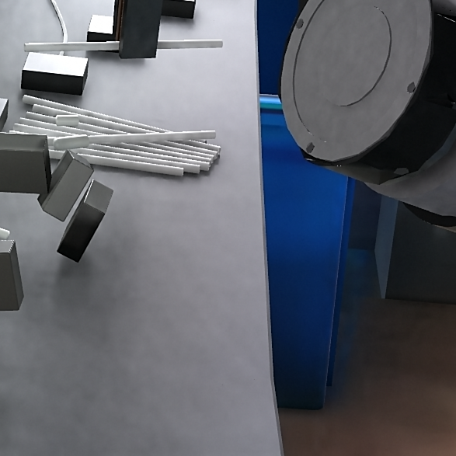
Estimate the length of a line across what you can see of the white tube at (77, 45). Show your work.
Actual size ≈ 4.3 cm
Opposite edges: (24, 47), (118, 45)
Size in the image = √((118 − 24)² + (47 − 45)²) = 94 px
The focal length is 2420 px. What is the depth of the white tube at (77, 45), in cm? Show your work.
Distance from the camera = focal length × actual size ÷ size in the image = 2420 × 4.3 ÷ 94 = 110.7 cm
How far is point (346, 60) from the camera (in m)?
0.809
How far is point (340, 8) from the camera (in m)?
0.820
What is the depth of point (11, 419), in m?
0.861
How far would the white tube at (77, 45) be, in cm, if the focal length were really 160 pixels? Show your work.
Distance from the camera = focal length × actual size ÷ size in the image = 160 × 4.3 ÷ 94 = 7.3 cm
